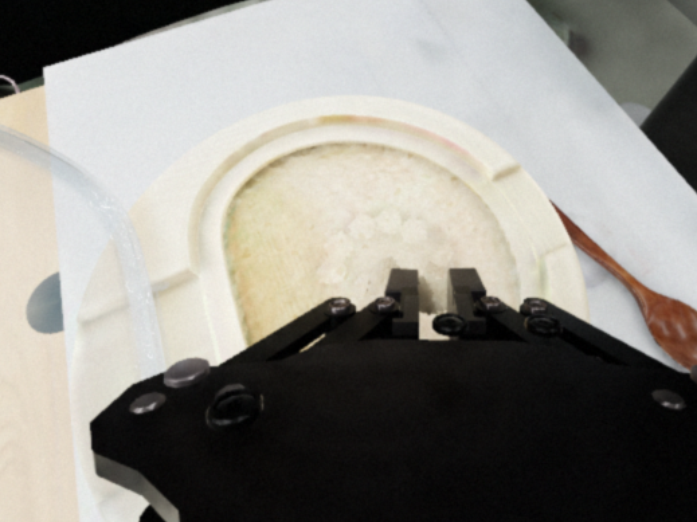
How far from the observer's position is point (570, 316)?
0.08 metres

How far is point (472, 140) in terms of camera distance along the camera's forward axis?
0.17 meters

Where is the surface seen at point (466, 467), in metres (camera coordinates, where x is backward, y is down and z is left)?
(-0.046, 0.022, -0.014)

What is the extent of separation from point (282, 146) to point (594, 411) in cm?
17.2

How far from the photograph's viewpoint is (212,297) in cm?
17.6

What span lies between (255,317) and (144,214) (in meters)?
0.06

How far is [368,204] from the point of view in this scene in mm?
183

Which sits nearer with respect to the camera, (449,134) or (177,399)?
(177,399)

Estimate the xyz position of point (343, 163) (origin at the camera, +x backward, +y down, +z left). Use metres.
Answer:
(-0.190, -0.050, -0.001)

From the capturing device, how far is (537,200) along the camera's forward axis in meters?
0.16

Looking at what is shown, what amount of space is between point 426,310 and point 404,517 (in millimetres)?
83

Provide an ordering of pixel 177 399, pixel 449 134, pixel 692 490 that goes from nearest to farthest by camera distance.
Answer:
1. pixel 692 490
2. pixel 177 399
3. pixel 449 134

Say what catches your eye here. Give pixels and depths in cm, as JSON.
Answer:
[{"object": "brown wooden spoon", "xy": [690, 329], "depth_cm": 26.0}]

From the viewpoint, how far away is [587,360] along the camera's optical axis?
6.2cm

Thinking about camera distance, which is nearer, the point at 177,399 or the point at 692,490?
the point at 692,490

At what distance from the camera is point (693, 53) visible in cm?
105.8

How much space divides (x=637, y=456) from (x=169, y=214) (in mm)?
179

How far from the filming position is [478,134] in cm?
17.1
